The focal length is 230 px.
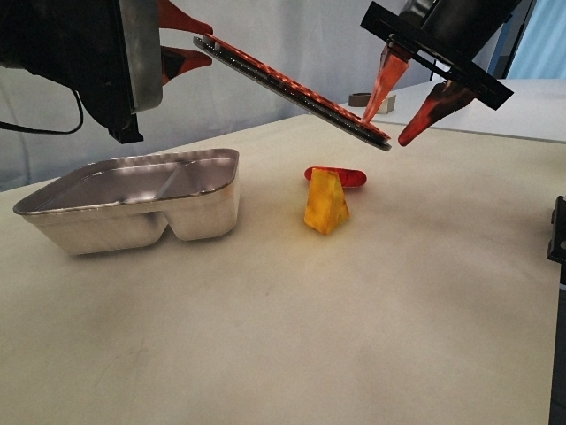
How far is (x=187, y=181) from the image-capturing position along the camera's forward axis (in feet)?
1.089

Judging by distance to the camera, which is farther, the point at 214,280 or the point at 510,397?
the point at 214,280

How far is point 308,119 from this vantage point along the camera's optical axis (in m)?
0.794

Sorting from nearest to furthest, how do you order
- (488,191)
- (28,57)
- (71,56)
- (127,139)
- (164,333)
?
(71,56) → (28,57) → (164,333) → (127,139) → (488,191)

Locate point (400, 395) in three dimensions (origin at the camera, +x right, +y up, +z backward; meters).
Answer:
(0.068, -0.105, -0.128)

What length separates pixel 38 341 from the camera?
0.592 feet

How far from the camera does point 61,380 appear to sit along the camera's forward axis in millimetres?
155

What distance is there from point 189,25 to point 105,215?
0.185m

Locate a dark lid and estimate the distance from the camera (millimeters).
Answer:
(273, 82), 205 millimeters

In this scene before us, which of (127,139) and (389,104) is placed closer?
(127,139)

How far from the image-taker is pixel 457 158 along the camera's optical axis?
0.404 metres

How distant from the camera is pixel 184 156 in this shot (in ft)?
1.129

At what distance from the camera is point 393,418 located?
0.396ft

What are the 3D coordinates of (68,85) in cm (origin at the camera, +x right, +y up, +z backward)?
(-11.0, 6.6, -12.3)

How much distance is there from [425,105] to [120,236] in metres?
0.359

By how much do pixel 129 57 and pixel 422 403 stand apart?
233mm

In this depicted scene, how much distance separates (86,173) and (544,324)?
19.67 inches

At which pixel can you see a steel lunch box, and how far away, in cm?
(139, 206), 22.4 cm

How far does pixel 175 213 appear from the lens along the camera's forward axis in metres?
0.235

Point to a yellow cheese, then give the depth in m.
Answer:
[326,197], 0.244 m
